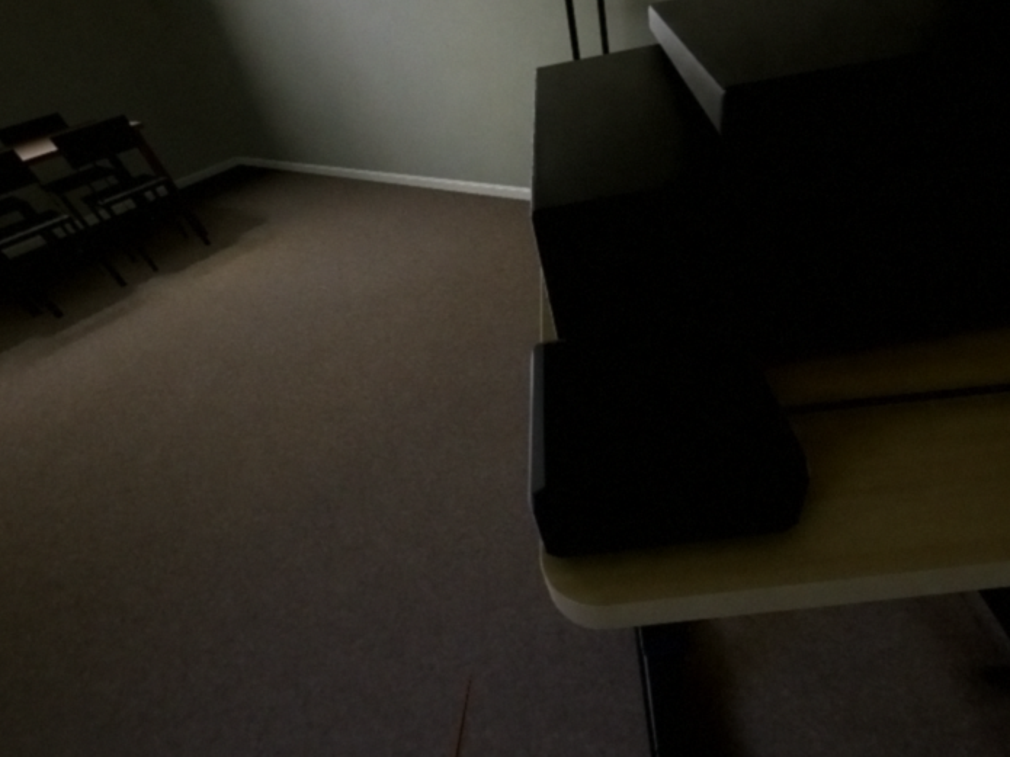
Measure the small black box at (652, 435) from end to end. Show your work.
Actual span ≈ 10.6 cm
Opposite edges: (529, 450), (787, 420)
Span in the image = √((787 - 529)² + (450 - 420)²) = 260 px
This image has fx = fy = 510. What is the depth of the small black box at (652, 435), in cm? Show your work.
Depth = focal length × actual span / span in the image = 510 × 10.6 / 260 = 20.8 cm
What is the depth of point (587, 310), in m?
0.28
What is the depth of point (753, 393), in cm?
21.9
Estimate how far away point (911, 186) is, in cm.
23.8
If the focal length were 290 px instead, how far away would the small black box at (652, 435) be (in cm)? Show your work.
Depth = focal length × actual span / span in the image = 290 × 10.6 / 260 = 11.8 cm
